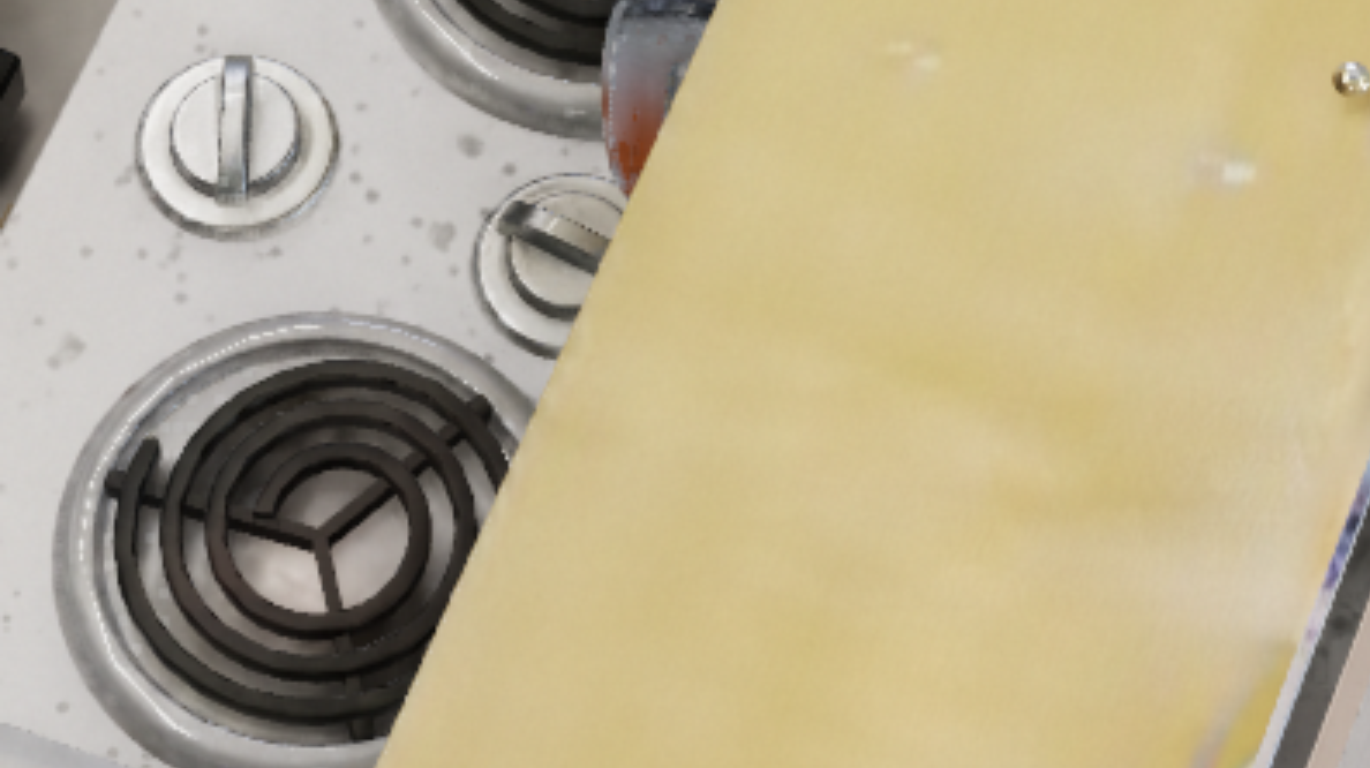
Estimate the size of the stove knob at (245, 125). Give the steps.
Actual size: about 3.7 cm
Opposite edges: (190, 186), (282, 87)
Size in the image = sqrt((282 - 190)^2 + (186 - 87)^2) = 135 px
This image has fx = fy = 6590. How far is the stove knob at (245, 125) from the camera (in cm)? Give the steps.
Distance = focal length * actual size / size in the image = 6590 * 3.7 / 135 = 180.6 cm
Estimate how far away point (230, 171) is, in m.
1.718
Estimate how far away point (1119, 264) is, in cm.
127.9
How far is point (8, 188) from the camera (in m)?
2.350
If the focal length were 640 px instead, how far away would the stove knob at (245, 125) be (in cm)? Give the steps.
Distance = focal length * actual size / size in the image = 640 * 3.7 / 135 = 17.5 cm
